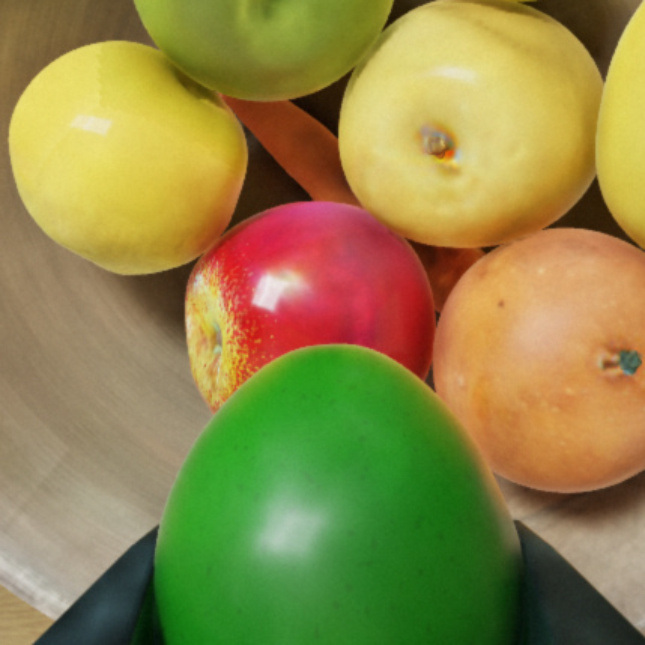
Question: The orange fruit at [534, 354] is how far from the camera, in metres?
Answer: 0.239 meters

Question: The yellow round fruit at [495, 74] is how far from the camera, in metres?
Answer: 0.241 meters

Question: What's the spatial distance between the orange fruit at [534, 354] and the green lemon at [376, 575], in metres?
Answer: 0.114 meters

Question: How far is the surface at [448, 244] away from the surface at [328, 105], in metres?
Answer: 0.080 meters

